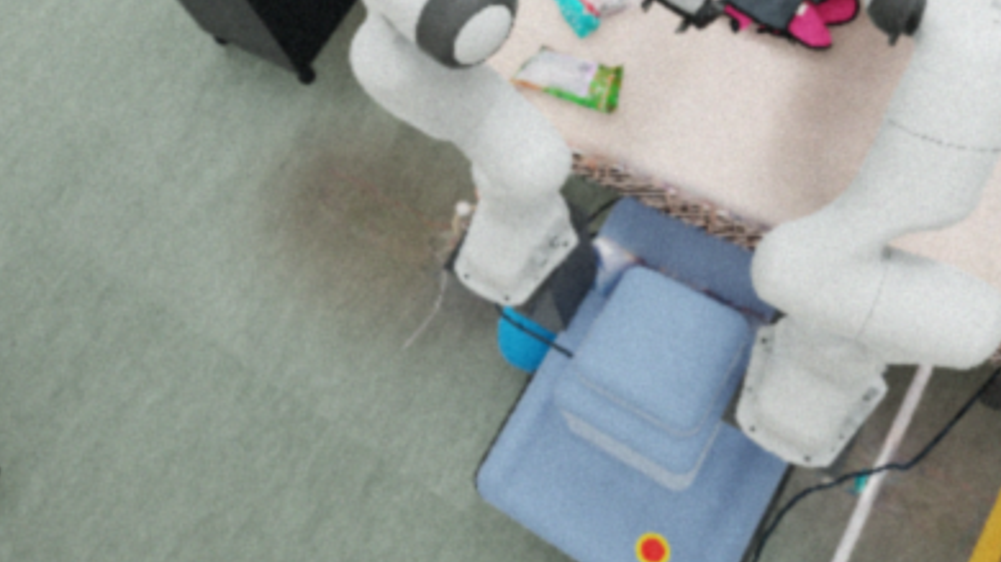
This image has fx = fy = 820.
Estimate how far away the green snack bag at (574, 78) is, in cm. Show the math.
Actual span ≈ 18.6 cm
Edges: (521, 65), (618, 90)
Span in the image = sqrt((618 - 521)^2 + (90 - 65)^2) = 100 px
Distance = focal length * actual span / span in the image = 820 * 18.6 / 100 = 152.5 cm
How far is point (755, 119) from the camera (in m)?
1.40
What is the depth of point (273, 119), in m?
2.52
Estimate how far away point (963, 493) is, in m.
1.72
